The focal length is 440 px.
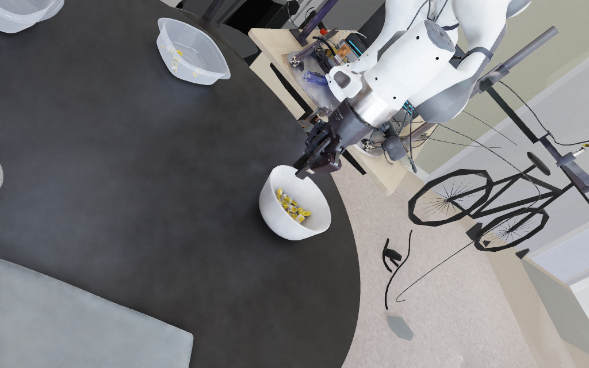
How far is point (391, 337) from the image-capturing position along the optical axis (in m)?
2.245

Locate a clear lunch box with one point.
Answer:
(197, 53)

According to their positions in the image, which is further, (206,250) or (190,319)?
(206,250)

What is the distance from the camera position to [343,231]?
41.66 inches

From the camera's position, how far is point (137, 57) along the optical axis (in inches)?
36.21

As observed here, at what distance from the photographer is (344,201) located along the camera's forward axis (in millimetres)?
2793

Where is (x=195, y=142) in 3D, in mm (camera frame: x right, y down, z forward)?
(-200, -83, 878)

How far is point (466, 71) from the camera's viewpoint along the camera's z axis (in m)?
0.788

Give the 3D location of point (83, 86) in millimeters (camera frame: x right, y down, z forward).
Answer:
(-370, -171, 763)

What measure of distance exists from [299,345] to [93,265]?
36.0 centimetres

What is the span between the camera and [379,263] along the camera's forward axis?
2.618 metres

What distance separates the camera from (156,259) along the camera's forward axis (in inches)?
25.60

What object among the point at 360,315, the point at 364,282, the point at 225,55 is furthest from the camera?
the point at 364,282

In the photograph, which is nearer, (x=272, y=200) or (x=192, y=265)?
(x=192, y=265)

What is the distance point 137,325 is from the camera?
54.0 cm

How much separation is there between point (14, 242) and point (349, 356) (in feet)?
5.530

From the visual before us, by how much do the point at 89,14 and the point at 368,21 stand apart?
1.094 m

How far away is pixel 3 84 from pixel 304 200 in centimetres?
57.5
